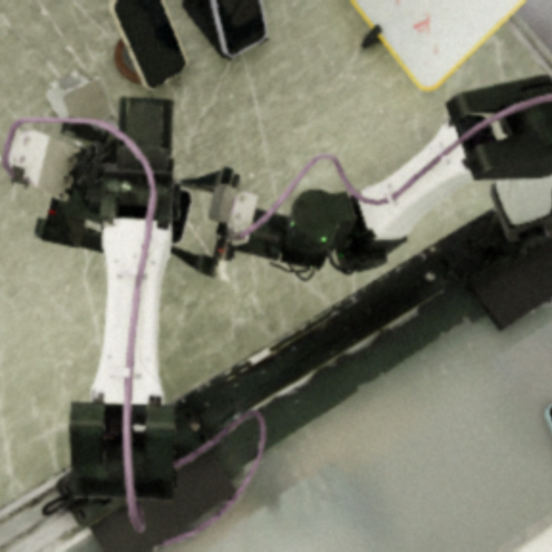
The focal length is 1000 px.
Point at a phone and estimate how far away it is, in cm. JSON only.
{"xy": [138, 16], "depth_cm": 140.2}
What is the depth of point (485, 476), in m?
1.319
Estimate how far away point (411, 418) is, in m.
1.336
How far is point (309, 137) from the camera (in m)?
1.472
